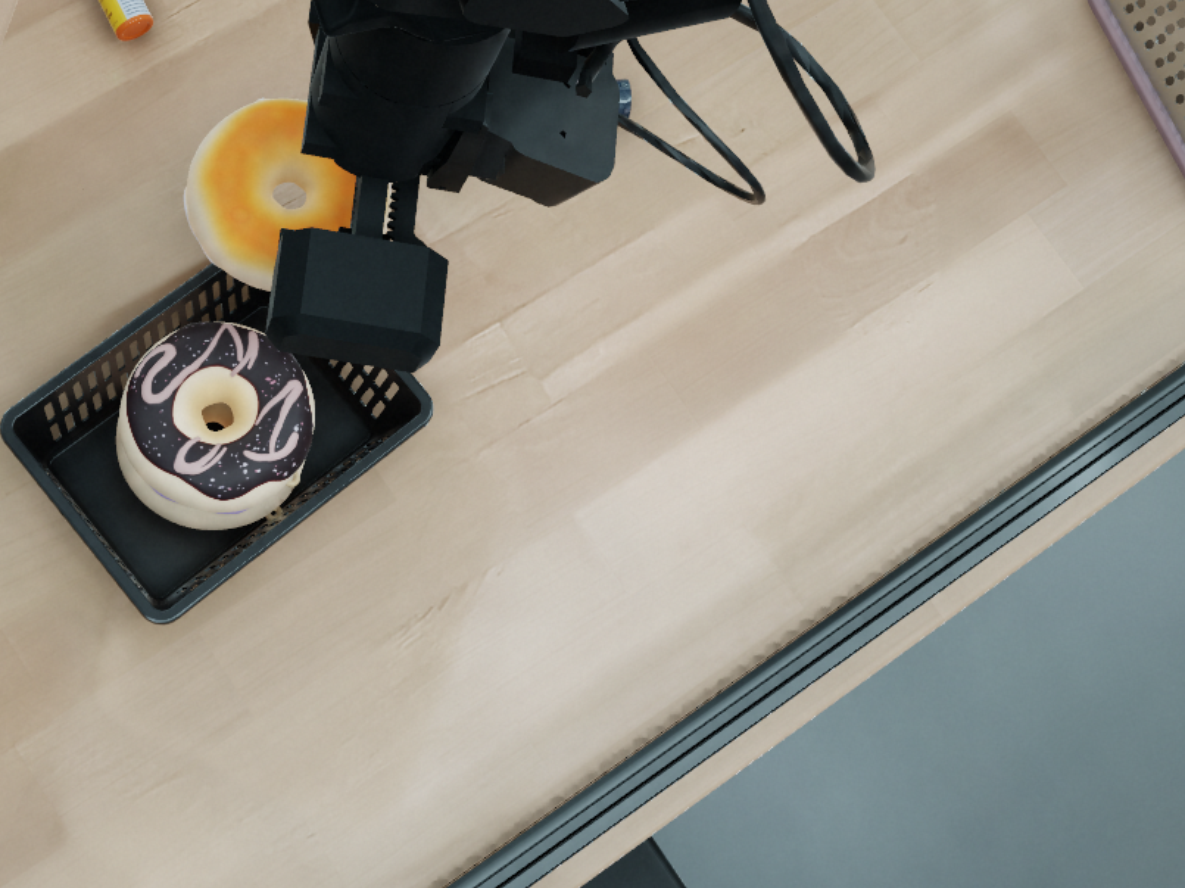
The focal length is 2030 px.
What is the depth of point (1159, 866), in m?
1.836
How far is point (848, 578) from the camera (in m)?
0.929
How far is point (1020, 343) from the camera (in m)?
0.978
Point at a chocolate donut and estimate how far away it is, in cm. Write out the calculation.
Position in the image: (170, 379)
Edge pixels: (119, 417), (314, 417)
Span in the image = 314 - 119 = 195 px
Actual span ≈ 8.1 cm
Depth = focal length · actual span / span in the image = 2030 · 8.1 / 195 = 84.3 cm
